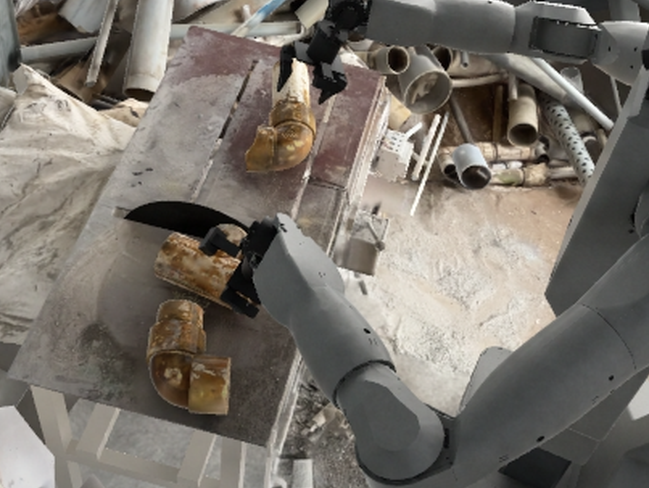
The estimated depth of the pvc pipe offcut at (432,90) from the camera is 3.1 m.
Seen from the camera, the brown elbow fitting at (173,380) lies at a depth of 1.6 m.
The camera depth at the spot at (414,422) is 1.2 m.
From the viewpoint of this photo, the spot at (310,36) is 3.1 m away.
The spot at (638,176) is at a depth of 1.3 m.
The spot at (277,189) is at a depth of 1.9 m.
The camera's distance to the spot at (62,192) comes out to 2.0 m.
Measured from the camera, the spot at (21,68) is 2.2 m away.
